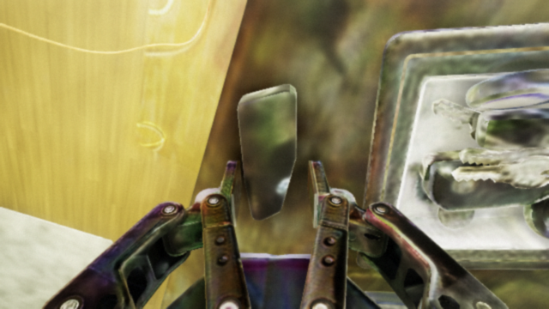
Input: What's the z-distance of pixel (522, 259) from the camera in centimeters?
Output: Pixel (522, 259) appears at a camera distance of 17.4cm.
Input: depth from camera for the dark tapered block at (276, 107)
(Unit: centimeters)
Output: From where the picture was taken, the dark tapered block at (276, 107) is about 14.1cm away.
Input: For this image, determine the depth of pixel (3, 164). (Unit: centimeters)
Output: From the viewpoint of this photo, pixel (3, 164) is 115.5cm away.
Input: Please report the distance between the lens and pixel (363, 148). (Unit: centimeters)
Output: The z-distance from the camera to pixel (363, 148) is 16.8cm.
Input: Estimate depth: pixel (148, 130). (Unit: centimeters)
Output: The estimated depth of pixel (148, 130) from the camera is 103.8cm.
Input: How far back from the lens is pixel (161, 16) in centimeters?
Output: In camera coordinates, pixel (161, 16) has a depth of 83.6cm.
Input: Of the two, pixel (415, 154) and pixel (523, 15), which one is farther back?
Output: For pixel (415, 154) versus pixel (523, 15), the deeper object is pixel (415, 154).
